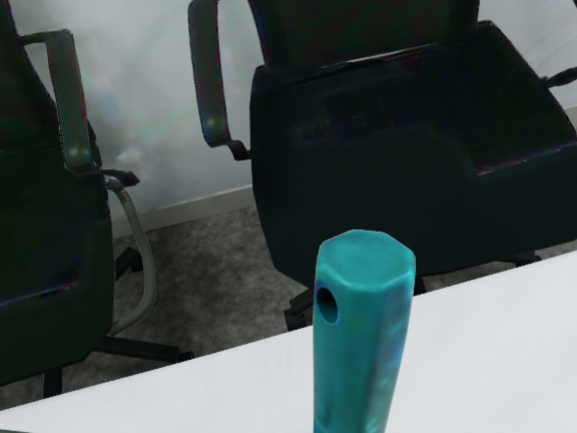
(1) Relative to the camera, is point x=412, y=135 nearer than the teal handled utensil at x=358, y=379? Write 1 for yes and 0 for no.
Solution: 0
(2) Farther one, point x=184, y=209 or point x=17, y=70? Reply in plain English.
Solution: Of point x=184, y=209 and point x=17, y=70, the camera is farther from point x=184, y=209.
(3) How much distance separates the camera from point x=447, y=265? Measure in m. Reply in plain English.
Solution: The range from the camera to point x=447, y=265 is 0.88 m.
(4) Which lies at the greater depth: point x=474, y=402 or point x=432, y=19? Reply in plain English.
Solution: Of point x=474, y=402 and point x=432, y=19, the one farther from the camera is point x=432, y=19.
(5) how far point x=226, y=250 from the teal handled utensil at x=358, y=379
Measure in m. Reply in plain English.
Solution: The teal handled utensil at x=358, y=379 lies at a distance from point x=226, y=250 of about 1.39 m.
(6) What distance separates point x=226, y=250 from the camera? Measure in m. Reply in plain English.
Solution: The estimated depth of point x=226, y=250 from the camera is 1.52 m.
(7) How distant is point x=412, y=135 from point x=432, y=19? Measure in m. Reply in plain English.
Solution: The straight-line distance between point x=432, y=19 and point x=412, y=135 is 0.24 m.
